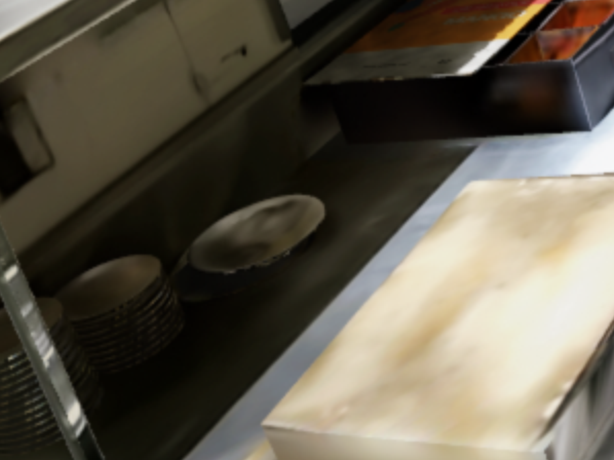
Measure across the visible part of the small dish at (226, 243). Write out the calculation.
True size ≈ 18.5 cm
Edges: (191, 268), (322, 203)
Apparent size = √((322 - 191)² + (268 - 203)²) = 146 px
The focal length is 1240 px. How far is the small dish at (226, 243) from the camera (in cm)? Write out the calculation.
Depth = focal length × true size / apparent size = 1240 × 18.5 / 146 = 157.1 cm
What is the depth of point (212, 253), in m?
1.602
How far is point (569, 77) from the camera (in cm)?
158.1
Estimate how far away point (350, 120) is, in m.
1.799
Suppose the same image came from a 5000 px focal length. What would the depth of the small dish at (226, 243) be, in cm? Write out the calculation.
Depth = focal length × true size / apparent size = 5000 × 18.5 / 146 = 633.6 cm
